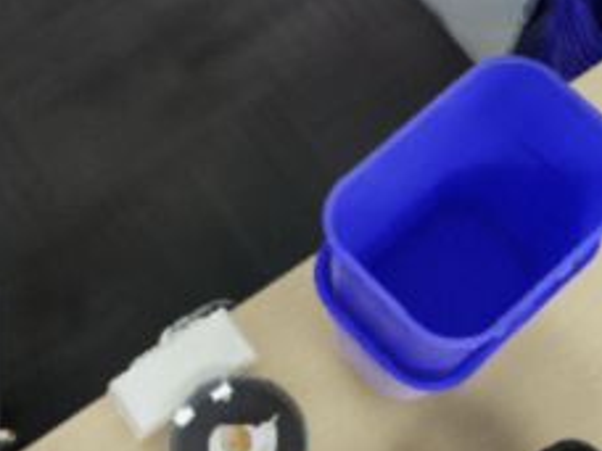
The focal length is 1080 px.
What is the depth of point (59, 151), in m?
2.298
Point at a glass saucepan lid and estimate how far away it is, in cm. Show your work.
Pixel: (260, 444)
Endpoints: (167, 445), (308, 445)
Span in pixels = 308 - 167 = 141 px
Actual span ≈ 16.8 cm
Distance = focal length * actual span / span in pixels = 1080 * 16.8 / 141 = 128.7 cm
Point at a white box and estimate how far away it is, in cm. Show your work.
Pixel: (146, 383)
Endpoints: (121, 412), (239, 330)
Span in pixels = sqrt((239 - 121)^2 + (412 - 330)^2) = 144 px
Actual span ≈ 17.6 cm
Distance = focal length * actual span / span in pixels = 1080 * 17.6 / 144 = 132.0 cm
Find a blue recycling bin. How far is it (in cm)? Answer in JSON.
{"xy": [436, 225], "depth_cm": 132.2}
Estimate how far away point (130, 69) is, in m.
2.357
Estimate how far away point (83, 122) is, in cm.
231.9
